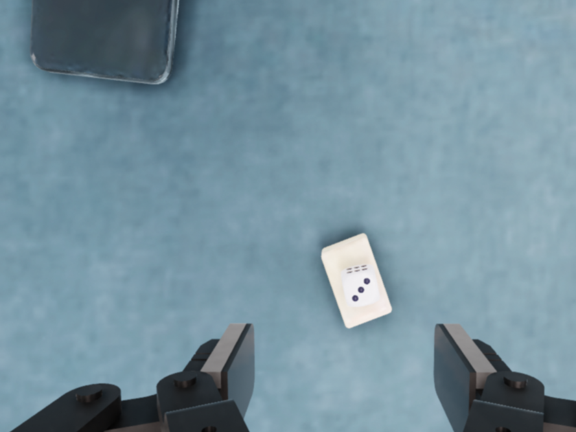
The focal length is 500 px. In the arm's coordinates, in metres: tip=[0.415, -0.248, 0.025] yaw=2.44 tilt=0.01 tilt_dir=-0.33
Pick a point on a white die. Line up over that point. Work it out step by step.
White die: pixel (365, 283)
Where the gripper would land: (342, 280)
Offset right in the image ≈ 0.010 m
Offset up in the image ≈ -0.001 m
Image right, in the arm's axes = (cos(yaw), sin(yaw)) = (cos(2.44), sin(2.44)) = (-0.764, 0.645)
Image up, in the arm's axes = (-sin(yaw), cos(yaw)) = (-0.645, -0.764)
Move = offset right × image right + offset up × image up = 0.010 × (-0.764, 0.645) + (-0.001) × (-0.645, -0.764) = (-0.007, 0.007) m
Target = tip + move = (0.415, -0.248) + (-0.007, 0.007) = (0.408, -0.241) m
Length of the move = √((-0.007)² + 0.007²) = 0.010 m
Lined up already (within 0.02 m)? 0.010 < 0.02, so yes
